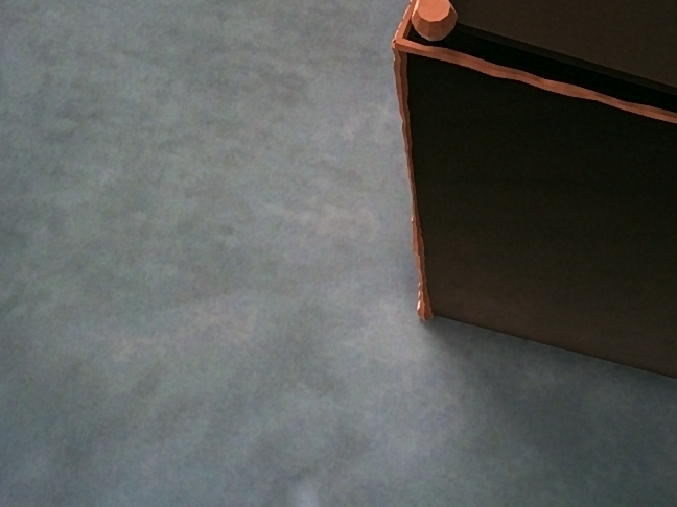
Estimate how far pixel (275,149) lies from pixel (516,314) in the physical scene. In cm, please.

6.1

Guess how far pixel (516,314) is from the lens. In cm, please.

13.8

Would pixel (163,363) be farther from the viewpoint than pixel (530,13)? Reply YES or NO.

YES

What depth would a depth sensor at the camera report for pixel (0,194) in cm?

17.6

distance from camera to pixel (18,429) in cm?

15.9

